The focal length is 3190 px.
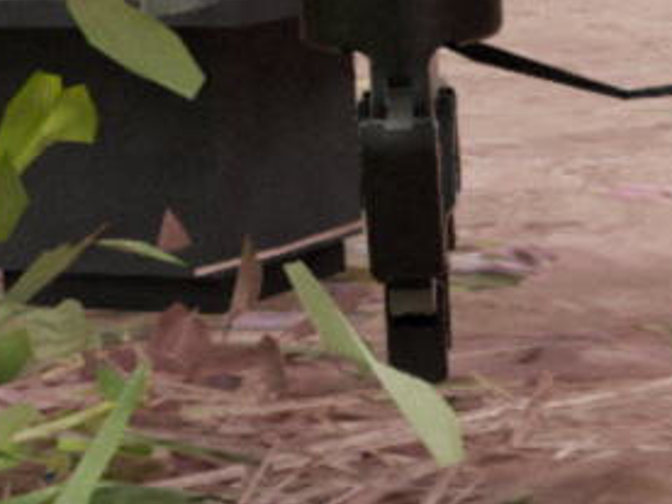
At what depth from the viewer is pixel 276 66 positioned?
145.2cm

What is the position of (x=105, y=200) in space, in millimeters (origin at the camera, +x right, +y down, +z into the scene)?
(-104, -23, 1441)

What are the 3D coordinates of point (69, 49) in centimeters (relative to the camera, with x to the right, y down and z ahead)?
(-12.0, -9.1, 143.7)

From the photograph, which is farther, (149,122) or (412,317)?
(149,122)

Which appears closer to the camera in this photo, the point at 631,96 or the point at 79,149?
the point at 631,96

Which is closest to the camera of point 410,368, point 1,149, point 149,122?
point 1,149

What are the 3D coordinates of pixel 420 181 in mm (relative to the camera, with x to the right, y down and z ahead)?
(30, -25, 1125)

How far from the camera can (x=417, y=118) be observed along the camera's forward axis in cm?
114.5

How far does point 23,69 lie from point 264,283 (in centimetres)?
14.7

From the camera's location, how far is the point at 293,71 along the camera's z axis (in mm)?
1465

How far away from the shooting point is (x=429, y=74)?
1150mm

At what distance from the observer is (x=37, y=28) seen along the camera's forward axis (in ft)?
4.737

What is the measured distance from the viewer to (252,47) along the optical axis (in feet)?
4.699

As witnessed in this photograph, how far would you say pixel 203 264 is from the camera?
4.663 ft

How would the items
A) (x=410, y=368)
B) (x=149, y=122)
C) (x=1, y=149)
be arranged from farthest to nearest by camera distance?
1. (x=149, y=122)
2. (x=410, y=368)
3. (x=1, y=149)

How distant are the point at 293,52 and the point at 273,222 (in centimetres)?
7.9

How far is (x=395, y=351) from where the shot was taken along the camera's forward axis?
1172 millimetres

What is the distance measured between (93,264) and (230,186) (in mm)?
78

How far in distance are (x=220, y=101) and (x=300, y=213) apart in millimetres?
89

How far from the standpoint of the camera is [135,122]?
142.7 cm
